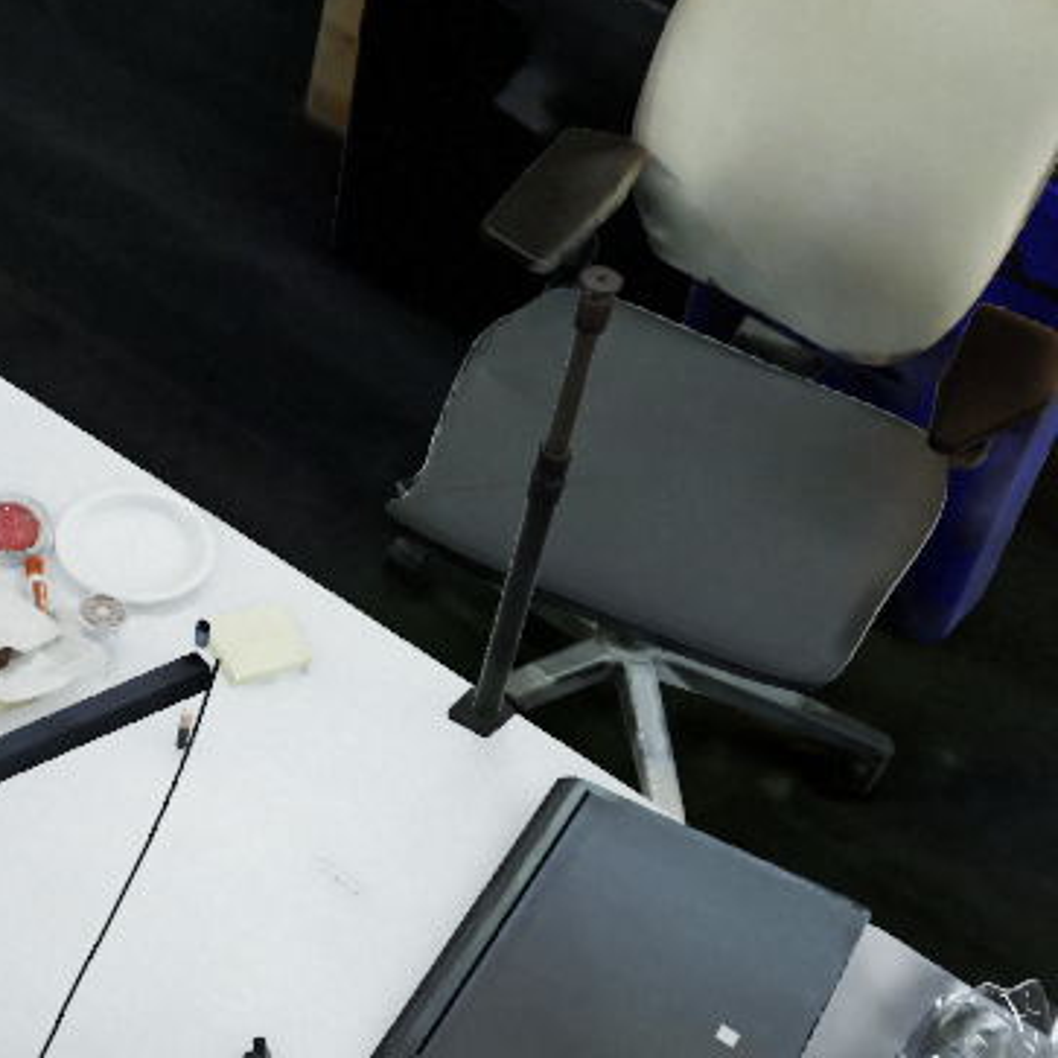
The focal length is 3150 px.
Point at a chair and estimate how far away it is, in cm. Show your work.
Position in the image: (899, 167)
Endpoints: (570, 128), (861, 364)
Span in the image = √((861 − 570)² + (364 − 128)²) = 375 px
Actual span ≈ 43.6 cm
Depth = focal length × actual span / span in the image = 3150 × 43.6 / 375 = 366.2 cm
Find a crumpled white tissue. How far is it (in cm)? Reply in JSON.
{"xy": [53, 633], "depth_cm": 283.1}
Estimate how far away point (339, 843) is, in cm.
273.5
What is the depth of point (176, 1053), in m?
2.545
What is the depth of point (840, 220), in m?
3.579
